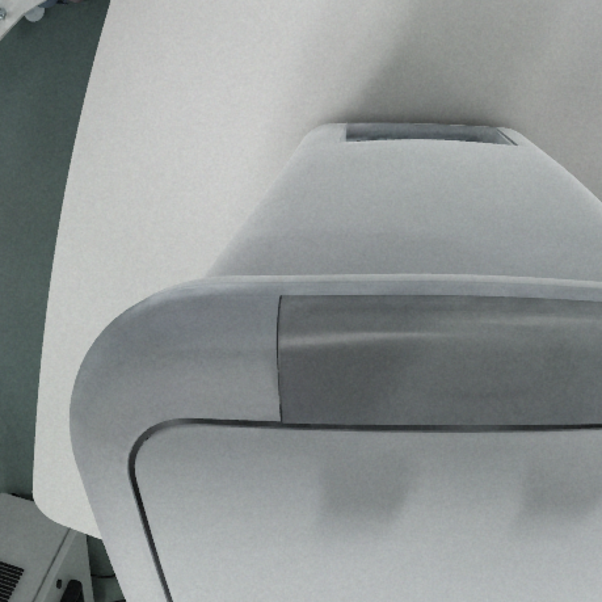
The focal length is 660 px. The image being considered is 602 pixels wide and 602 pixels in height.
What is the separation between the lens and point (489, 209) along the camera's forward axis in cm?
22.5

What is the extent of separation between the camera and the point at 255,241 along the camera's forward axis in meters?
0.206

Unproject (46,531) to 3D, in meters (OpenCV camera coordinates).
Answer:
(-0.678, 0.578, 1.576)

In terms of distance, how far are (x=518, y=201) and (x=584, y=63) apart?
0.761 feet

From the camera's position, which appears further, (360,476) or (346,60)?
(346,60)

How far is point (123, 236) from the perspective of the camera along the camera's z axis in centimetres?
49.8

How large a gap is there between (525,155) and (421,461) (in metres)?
0.229

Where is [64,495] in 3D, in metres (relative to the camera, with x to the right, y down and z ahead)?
(-0.244, 0.190, 0.627)

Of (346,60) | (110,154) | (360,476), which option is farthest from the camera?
(110,154)

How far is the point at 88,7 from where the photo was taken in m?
1.138

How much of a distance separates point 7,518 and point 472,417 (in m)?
1.757

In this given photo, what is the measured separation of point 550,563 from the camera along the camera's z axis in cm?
14.5

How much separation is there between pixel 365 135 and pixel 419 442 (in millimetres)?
332

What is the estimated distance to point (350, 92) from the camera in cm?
43.1

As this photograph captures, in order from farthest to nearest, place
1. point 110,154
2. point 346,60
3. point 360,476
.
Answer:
point 110,154, point 346,60, point 360,476

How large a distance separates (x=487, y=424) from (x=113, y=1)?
1.355 feet

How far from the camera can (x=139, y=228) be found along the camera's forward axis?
1.620ft

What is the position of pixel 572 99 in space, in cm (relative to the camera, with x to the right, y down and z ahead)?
(17.9, -14.0, 41.0)

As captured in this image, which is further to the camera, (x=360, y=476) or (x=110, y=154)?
(x=110, y=154)

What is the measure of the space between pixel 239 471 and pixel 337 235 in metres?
0.087

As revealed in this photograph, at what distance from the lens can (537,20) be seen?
39.2 centimetres

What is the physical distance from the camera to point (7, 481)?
5.528 feet
